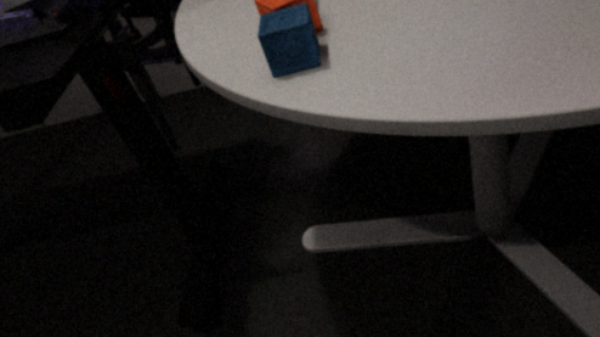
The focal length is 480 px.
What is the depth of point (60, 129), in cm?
216.2
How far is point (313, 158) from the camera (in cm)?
157.0
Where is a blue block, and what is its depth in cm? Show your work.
Position in the image: (296, 39)
Endpoints: (279, 9), (297, 72)
Span in pixels = √((297 − 279)² + (72 − 9)²) = 66 px
Physical span ≈ 7.4 cm
Distance from the camera = focal length × physical span / span in pixels = 480 × 7.4 / 66 = 53.8 cm
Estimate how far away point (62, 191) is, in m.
1.777
